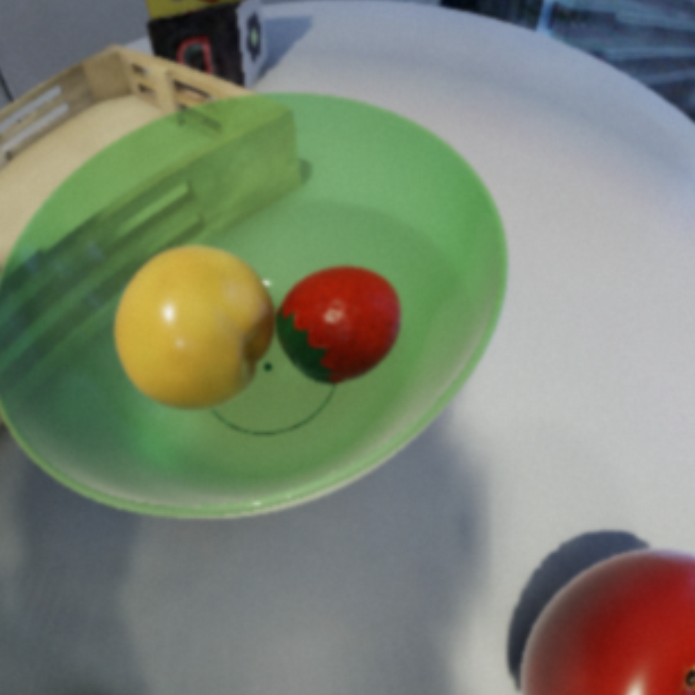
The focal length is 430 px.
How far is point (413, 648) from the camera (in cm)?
13.3
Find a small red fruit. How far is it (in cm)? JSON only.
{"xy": [342, 313], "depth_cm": 14.0}
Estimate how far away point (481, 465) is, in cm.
16.4
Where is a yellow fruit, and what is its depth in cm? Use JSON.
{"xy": [211, 347], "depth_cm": 12.8}
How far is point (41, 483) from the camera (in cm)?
15.2
